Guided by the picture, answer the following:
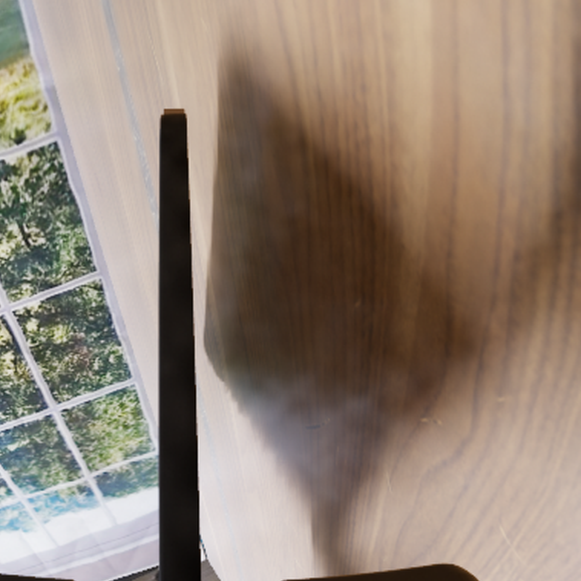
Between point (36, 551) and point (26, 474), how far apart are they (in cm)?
27.3

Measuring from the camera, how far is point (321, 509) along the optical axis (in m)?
0.352

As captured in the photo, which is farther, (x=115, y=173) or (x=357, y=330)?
(x=115, y=173)

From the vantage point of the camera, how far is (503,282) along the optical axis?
150 mm

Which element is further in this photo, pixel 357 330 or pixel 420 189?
pixel 357 330

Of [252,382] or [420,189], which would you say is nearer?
[420,189]

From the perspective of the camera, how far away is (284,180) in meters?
0.231

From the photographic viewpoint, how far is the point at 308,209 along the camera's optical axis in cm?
22.4

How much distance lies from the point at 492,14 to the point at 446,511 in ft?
0.607

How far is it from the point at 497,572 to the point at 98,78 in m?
0.413

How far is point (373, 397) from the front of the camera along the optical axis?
0.784ft

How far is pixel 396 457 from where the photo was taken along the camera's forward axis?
24.0cm

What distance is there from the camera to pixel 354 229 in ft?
0.665

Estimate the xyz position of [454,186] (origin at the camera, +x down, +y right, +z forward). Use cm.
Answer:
(-2.9, 4.6, 15.2)

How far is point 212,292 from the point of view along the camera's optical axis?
37.1 cm

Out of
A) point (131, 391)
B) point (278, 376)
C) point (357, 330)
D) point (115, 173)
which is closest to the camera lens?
point (357, 330)

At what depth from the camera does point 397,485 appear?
0.248 meters

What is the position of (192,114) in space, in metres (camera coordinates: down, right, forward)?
(-0.092, -0.049, 0.281)

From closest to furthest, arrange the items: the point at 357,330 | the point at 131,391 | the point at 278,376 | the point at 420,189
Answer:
the point at 420,189
the point at 357,330
the point at 278,376
the point at 131,391

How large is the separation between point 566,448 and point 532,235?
63 mm

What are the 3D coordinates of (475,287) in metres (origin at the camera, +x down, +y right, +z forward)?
(-0.001, 0.055, 0.161)

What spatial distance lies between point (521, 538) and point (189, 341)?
0.451 feet

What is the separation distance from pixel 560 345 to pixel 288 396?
0.205 meters
